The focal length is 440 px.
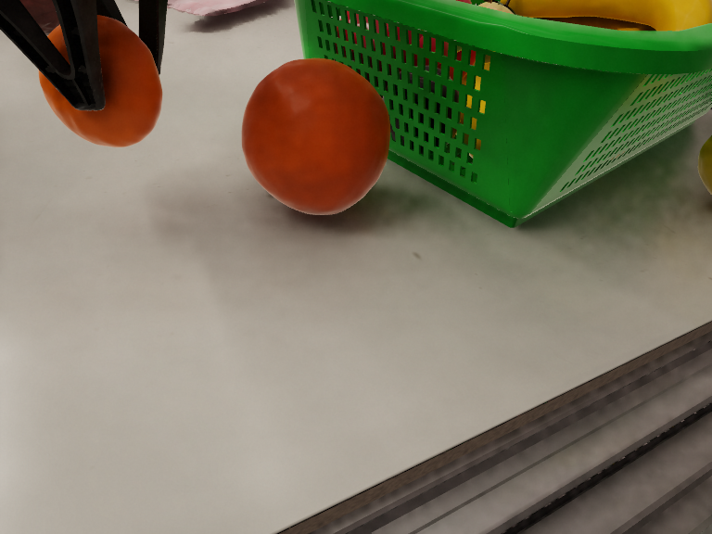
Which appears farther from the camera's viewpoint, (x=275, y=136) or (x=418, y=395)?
(x=275, y=136)

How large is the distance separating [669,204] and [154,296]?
0.298 meters

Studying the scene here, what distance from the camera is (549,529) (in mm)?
150

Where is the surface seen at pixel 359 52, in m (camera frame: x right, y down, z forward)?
(0.002, -0.122, 0.249)

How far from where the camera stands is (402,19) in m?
0.188

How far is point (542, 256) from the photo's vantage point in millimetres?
221

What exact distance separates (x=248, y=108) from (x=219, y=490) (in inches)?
6.24

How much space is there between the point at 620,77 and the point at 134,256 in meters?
0.219

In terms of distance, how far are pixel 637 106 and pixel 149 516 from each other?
0.254 meters

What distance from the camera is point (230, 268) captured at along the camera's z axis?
0.197 meters

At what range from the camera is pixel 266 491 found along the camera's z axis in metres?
0.125

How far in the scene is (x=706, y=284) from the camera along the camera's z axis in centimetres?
21.3

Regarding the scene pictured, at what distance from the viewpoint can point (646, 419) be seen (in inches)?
6.57

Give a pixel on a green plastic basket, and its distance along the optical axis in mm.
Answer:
[617, 82], 175 mm

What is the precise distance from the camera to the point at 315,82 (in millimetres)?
187

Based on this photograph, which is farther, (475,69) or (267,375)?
(475,69)

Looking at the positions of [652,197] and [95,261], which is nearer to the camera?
[95,261]

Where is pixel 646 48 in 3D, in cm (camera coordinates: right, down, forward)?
(9.9, -7.4, 14.9)

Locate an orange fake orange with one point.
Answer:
(326, 117)
